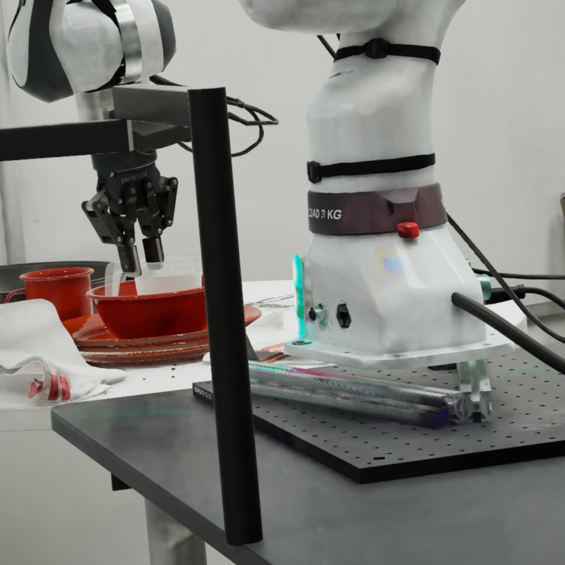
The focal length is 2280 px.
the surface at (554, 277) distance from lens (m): 2.21
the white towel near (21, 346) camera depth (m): 2.57
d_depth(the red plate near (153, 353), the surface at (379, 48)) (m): 0.58
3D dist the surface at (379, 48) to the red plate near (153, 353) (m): 0.68
